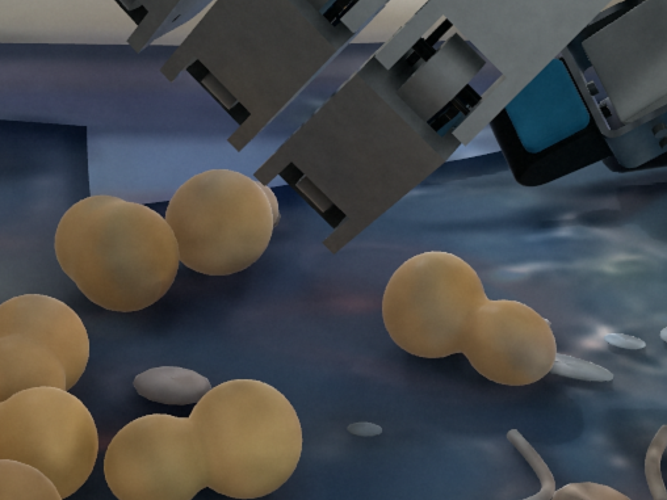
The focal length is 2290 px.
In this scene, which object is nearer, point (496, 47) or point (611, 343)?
point (496, 47)

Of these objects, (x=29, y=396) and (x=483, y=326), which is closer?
(x=29, y=396)

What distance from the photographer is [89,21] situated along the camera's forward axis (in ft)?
2.335

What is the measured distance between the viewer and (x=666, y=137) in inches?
22.99

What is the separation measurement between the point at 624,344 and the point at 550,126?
0.064 metres

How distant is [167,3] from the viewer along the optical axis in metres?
0.506

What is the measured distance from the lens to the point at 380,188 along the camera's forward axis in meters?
0.502

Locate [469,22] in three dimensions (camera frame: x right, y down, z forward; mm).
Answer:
(28, -46, 468)

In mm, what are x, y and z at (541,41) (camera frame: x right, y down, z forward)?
(42, -43, 468)

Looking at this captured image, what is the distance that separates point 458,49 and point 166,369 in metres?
0.154

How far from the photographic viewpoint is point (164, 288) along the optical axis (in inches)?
24.19

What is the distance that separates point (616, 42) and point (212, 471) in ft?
0.503

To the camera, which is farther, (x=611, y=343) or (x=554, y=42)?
(x=611, y=343)

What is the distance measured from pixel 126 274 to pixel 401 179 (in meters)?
0.132

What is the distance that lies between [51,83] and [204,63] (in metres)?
0.223

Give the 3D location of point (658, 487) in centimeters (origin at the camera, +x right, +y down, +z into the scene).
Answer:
(7.7, 5.7, 54.5)

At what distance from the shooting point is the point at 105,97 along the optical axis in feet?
2.360

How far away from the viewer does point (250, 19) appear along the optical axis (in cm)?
49.3

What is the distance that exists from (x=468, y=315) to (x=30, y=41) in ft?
0.630

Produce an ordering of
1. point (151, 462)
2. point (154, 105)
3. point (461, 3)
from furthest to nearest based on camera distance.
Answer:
point (154, 105)
point (151, 462)
point (461, 3)

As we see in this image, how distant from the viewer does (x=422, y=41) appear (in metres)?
0.478

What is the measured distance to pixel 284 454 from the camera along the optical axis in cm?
53.8

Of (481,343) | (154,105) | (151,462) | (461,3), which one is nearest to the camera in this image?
(461,3)
